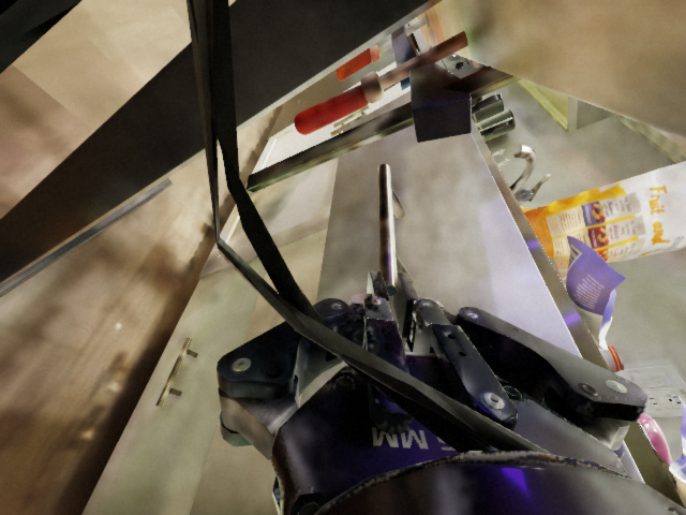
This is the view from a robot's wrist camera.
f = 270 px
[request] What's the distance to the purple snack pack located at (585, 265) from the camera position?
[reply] The depth is 27.5 centimeters.
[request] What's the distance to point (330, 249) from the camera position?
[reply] The depth is 26.7 centimeters.
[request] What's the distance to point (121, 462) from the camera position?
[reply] The depth is 50.8 centimeters.
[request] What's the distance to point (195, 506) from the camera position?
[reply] The depth is 37.2 centimeters.
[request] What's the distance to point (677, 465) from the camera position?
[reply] The depth is 18.7 centimeters.
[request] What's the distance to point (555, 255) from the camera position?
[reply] The depth is 50.4 centimeters.
